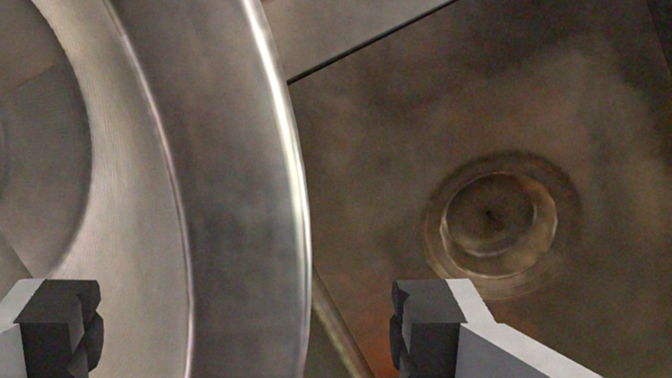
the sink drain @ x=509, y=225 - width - 8.2 centimeters
